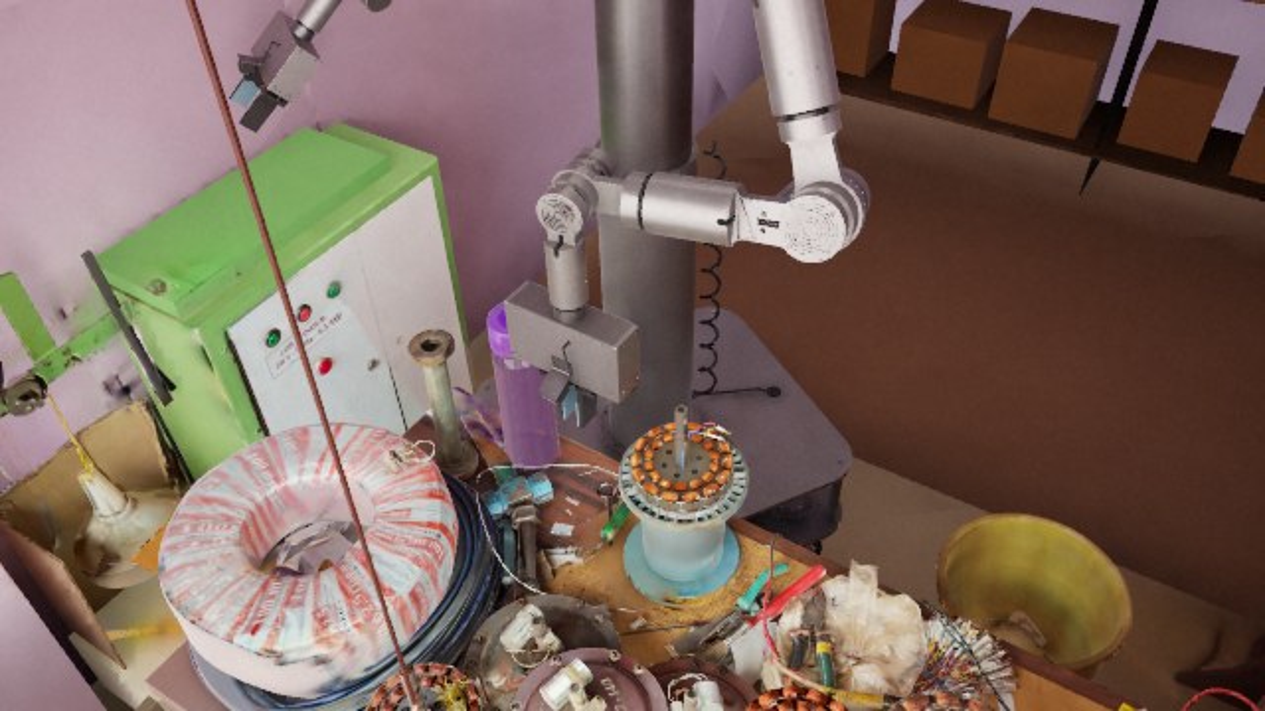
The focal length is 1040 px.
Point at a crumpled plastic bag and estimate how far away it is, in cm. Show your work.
Location: (894, 629)
Edge pixels: (796, 600), (924, 663)
Span in the image = √((924 − 796)² + (663 − 600)²) = 143 px
Real span ≈ 16.2 cm
Distance from the camera = focal length × real span ÷ span in the image = 1040 × 16.2 ÷ 143 = 117.8 cm
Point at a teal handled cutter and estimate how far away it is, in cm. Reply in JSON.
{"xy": [736, 615], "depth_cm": 126.0}
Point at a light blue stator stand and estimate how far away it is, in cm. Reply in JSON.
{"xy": [680, 577], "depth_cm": 129.1}
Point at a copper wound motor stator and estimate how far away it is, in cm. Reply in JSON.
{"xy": [680, 461], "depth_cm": 120.1}
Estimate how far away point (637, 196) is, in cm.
101.8
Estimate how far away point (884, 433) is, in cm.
250.0
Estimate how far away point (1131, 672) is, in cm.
201.9
